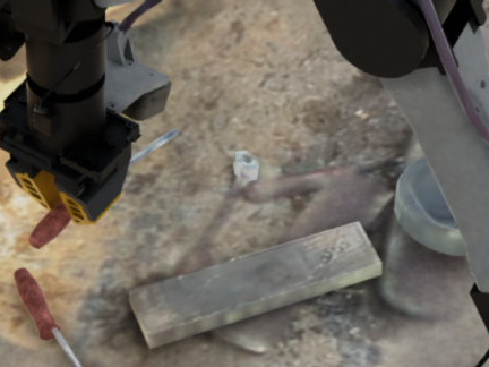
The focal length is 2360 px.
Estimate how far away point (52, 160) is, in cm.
171.2
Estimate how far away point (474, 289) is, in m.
1.617
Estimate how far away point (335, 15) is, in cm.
146.9
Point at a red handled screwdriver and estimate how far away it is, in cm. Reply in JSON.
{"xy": [39, 241], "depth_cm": 176.4}
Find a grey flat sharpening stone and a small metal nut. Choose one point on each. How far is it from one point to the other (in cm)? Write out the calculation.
Grey flat sharpening stone: at (316, 263), depth: about 180.7 cm
Small metal nut: at (243, 168), depth: about 188.2 cm
Difference across the image: about 9.3 cm
Depth difference = 188.2 - 180.7 = 7.5 cm
Straight-line distance = sqrt(difference across the image^2 + depth difference^2) = sqrt(9.3^2 + 7.5^2) = 11.9 cm
